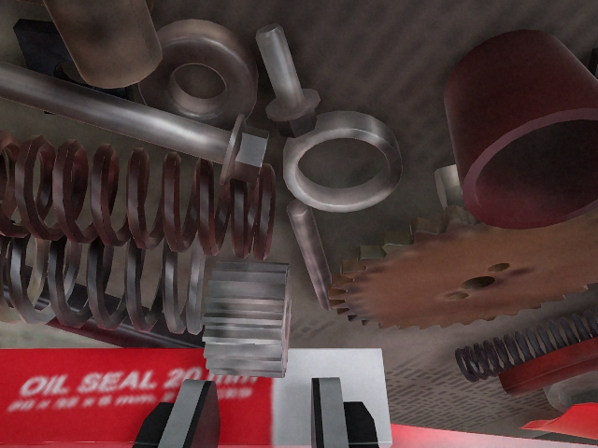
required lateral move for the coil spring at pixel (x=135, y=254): Left.
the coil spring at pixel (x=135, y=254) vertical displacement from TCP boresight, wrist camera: Up by 45 millimeters.
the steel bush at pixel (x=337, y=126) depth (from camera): 81 millimeters.
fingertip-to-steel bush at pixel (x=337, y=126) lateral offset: Right by 16 millimeters.
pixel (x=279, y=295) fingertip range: 33 millimeters.
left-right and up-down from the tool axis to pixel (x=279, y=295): Right by 5 millimeters; up by 32 millimeters.
